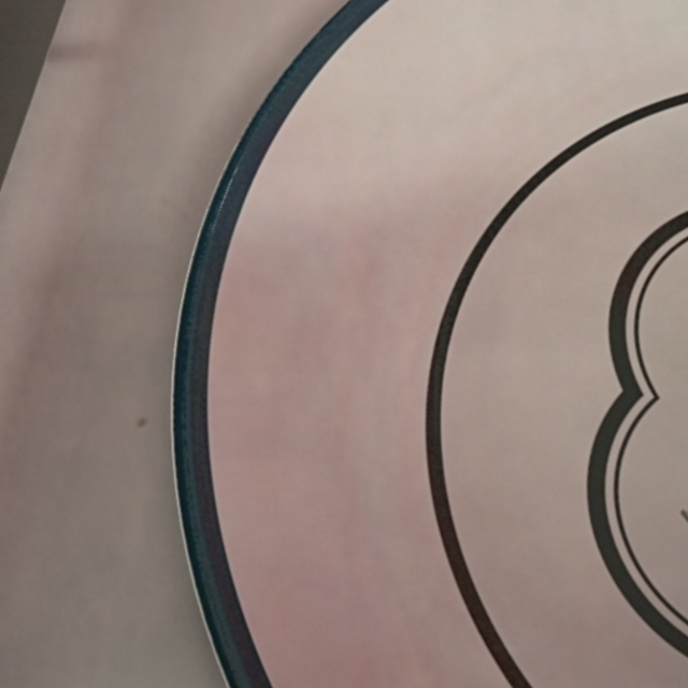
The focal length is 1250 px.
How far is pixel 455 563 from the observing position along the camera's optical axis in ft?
0.575

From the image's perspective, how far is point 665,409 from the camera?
187 mm

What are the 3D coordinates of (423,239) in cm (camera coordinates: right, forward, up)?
(1.2, 19.6, 1.7)

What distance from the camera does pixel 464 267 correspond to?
0.196m

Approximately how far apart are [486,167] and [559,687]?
8.2cm

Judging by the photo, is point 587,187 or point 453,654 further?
point 587,187

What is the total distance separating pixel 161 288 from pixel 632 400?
7.7 cm

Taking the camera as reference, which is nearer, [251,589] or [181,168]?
[251,589]

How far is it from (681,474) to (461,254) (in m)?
0.047

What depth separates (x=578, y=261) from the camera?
19.8 cm

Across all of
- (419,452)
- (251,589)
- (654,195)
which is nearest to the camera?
(251,589)

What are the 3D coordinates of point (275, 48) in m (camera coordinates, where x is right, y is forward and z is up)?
(-0.012, 0.225, 0.054)

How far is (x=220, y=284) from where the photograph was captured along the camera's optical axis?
6.93 inches

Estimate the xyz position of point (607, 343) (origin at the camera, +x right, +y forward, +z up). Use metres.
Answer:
(0.040, 0.192, 0.000)

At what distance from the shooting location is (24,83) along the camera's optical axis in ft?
0.627

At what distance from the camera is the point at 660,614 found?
0.174 metres

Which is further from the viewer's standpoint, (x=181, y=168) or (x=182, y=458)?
(x=181, y=168)

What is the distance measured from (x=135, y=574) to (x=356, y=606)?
3.6 cm

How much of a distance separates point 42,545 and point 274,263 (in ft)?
0.178

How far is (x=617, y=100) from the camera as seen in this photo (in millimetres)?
209

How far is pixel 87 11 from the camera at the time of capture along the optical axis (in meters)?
0.230

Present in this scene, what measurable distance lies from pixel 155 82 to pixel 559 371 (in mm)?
90

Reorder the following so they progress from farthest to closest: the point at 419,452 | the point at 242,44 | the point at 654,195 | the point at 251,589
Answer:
the point at 242,44
the point at 654,195
the point at 419,452
the point at 251,589
